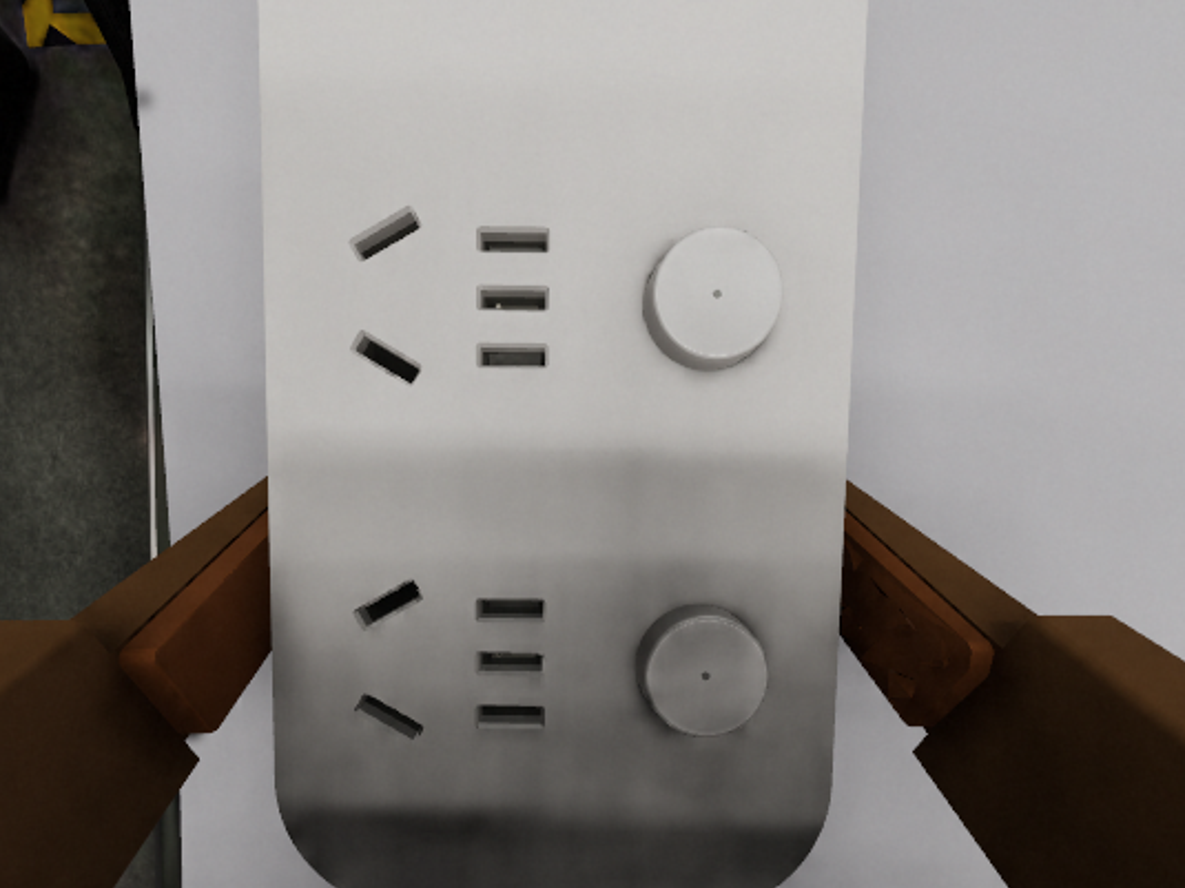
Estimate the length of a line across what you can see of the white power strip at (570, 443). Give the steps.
Real size ≈ 6.6 cm
Edge pixels: (268, 443), (848, 443)
Size in pixels = 848 - 268 = 580 px
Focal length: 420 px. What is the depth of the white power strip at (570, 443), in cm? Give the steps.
Distance from the camera = focal length * real size / size in pixels = 420 * 6.6 / 580 = 4.8 cm
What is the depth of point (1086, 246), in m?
0.084
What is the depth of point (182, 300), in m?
0.084
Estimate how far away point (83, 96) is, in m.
0.714
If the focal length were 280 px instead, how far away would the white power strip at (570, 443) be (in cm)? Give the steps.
Distance from the camera = focal length * real size / size in pixels = 280 * 6.6 / 580 = 3.2 cm
